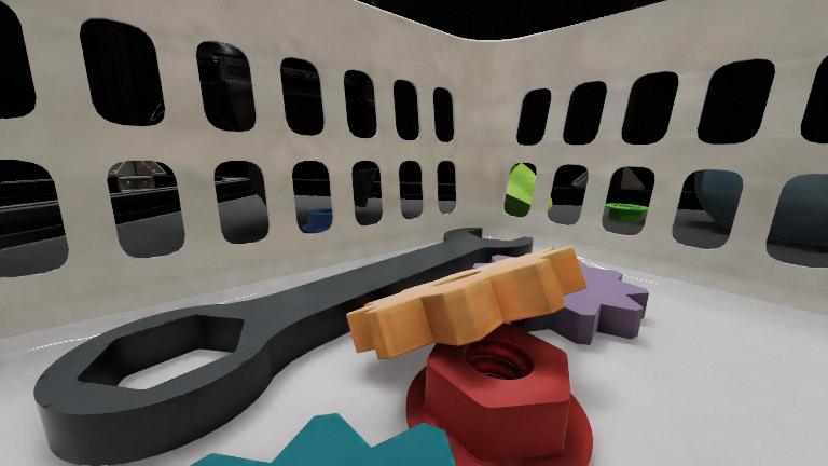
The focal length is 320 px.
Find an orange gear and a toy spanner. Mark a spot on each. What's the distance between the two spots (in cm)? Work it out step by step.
Orange gear: at (458, 307), depth ≈ 5.1 cm
Toy spanner: at (145, 423), depth ≈ 5.0 cm
Difference across the image ≈ 5.2 cm
Depth difference = 5.1 − 5.0 = 0.1 cm
Total distance = √(difference across the image² + depth difference²) = √(5.2² + 0.1²) = 5.2 cm
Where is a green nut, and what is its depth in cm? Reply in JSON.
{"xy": [628, 215], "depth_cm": 28.1}
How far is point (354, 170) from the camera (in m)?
0.263
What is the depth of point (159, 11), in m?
0.093
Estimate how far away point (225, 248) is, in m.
0.107
